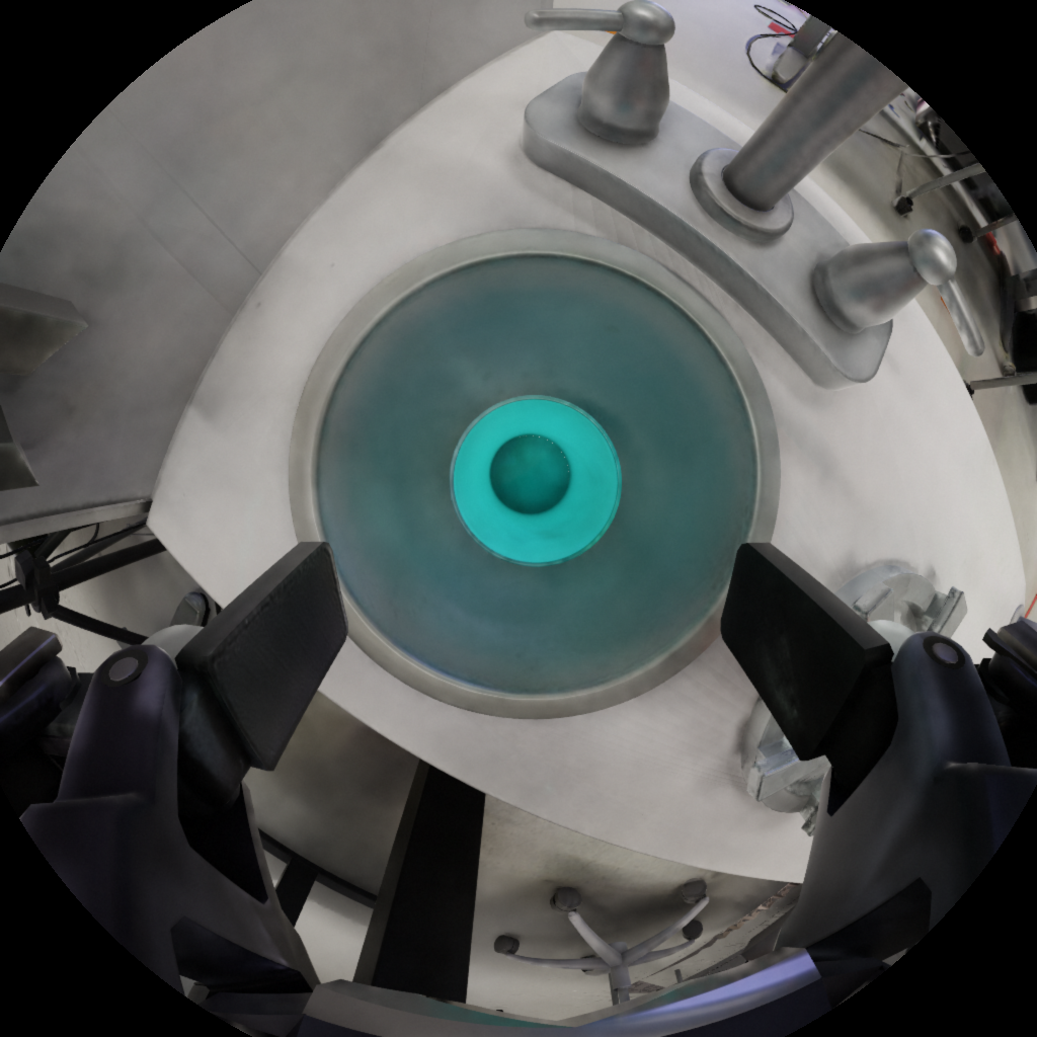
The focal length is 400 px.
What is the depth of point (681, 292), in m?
0.107
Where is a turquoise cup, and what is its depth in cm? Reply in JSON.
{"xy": [516, 469], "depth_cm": 17.5}
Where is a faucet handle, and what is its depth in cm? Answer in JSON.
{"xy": [629, 86], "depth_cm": 6.3}
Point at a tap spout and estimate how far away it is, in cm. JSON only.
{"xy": [777, 151], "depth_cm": 5.8}
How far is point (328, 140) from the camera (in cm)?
8.2
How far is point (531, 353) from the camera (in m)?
0.156
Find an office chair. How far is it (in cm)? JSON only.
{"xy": [619, 962], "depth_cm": 57.7}
